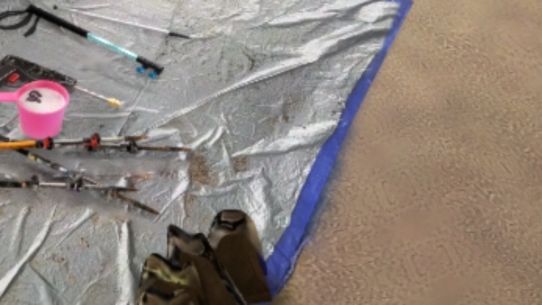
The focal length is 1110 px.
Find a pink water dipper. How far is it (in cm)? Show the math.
Location: (36, 127)
Edges: (18, 89), (27, 135)
Size in pixels = √((27 - 18)² + (135 - 89)²) = 47 px
Physical size ≈ 13.2 cm
Depth = focal length × physical size / size in pixels = 1110 × 13.2 / 47 = 311.7 cm
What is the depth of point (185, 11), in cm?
375.7
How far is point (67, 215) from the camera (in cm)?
292.1
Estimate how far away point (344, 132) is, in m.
3.34
